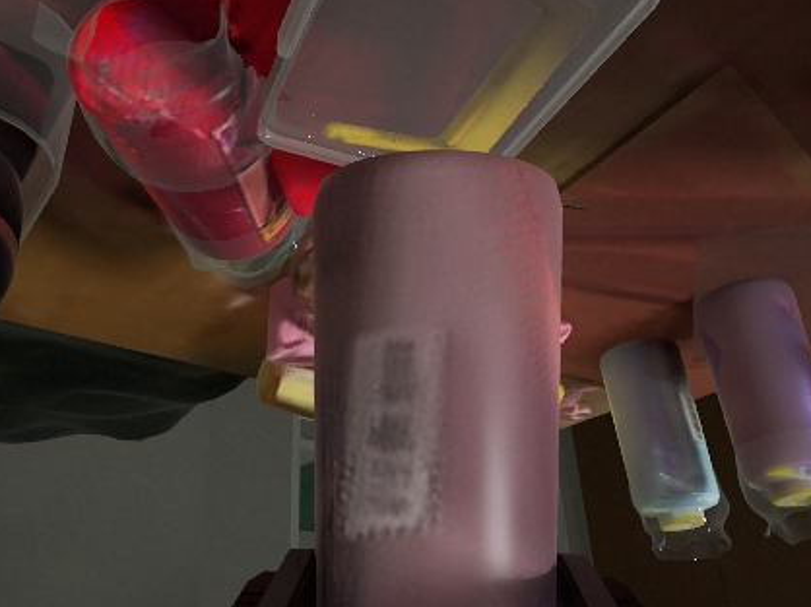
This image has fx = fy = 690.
Which way should the end effector shift to line up with the light blue cylinder @ column 662, row 474, left or right? Answer in a sentence.
=> The lateral correction needed for the light blue cylinder @ column 662, row 474 is to the right.
Are my finger tips less than 9 inches off from the purple cylinder @ column 782, row 447? True or false?
=> False.
How much further along its pointing direction must the tool tip go to reach the level of the light blue cylinder @ column 662, row 474, in inches? Answer in a sentence.
=> Counting only the direction the gripper points, the light blue cylinder @ column 662, row 474 is ahead of the jaw tips by 10.9 inches.
